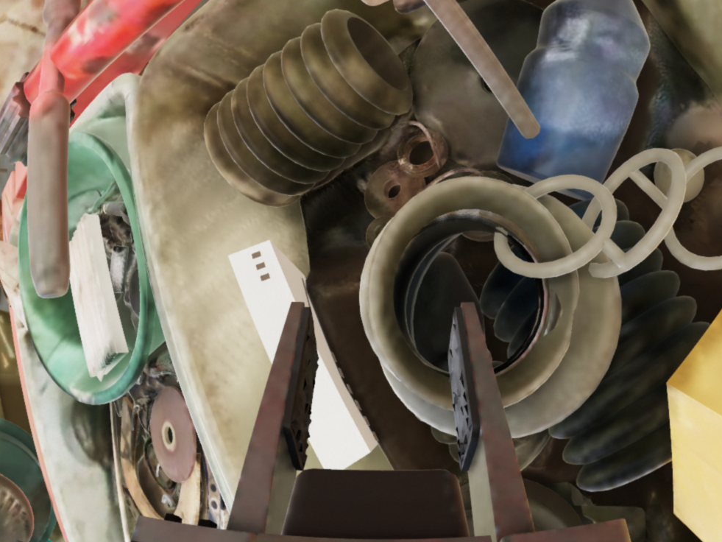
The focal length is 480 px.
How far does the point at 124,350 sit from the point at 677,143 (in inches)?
17.20

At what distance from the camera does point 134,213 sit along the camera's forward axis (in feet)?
1.076

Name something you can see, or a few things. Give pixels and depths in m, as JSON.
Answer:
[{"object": "brown rubber bellows", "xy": [298, 89], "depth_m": 0.268}]

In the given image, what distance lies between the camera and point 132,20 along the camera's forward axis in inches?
7.81

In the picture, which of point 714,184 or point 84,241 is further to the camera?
point 84,241

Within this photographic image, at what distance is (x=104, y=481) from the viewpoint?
496 millimetres

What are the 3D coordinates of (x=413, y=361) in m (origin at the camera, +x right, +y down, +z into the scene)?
(0.018, 0.031, 0.156)

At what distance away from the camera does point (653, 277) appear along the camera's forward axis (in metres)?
0.194

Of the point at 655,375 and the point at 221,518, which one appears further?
the point at 221,518

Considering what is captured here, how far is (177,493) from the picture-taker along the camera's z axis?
1.513 ft

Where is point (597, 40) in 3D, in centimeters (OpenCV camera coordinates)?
(11.5, -11.3, 19.3)

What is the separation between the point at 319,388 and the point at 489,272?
0.146 meters

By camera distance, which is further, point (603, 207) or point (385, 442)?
point (385, 442)

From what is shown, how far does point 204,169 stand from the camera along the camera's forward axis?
337 millimetres

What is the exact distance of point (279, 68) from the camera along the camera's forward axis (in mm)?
284

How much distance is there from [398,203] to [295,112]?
89mm

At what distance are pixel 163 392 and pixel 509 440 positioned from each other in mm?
405

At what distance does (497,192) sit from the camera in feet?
0.532
